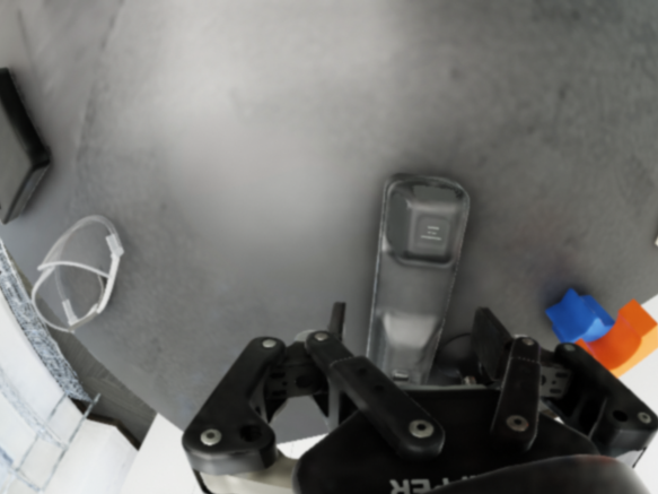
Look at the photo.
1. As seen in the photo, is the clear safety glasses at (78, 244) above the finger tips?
Yes.
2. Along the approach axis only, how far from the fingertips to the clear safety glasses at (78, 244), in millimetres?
Roughly 6 millimetres.
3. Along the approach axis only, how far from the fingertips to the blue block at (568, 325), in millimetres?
Roughly 17 millimetres.
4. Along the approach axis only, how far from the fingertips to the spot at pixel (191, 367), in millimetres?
Roughly 70 millimetres.
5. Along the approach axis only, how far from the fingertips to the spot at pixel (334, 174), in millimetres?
Roughly 28 millimetres.
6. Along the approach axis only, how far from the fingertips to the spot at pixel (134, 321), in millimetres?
Roughly 60 millimetres.
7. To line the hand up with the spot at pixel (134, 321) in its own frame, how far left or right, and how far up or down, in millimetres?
Move 229 millimetres to the left and 42 millimetres down.
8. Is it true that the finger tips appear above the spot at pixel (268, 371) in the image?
Yes.
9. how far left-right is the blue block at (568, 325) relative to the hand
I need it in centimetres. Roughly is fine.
Something like 12 centimetres to the right.
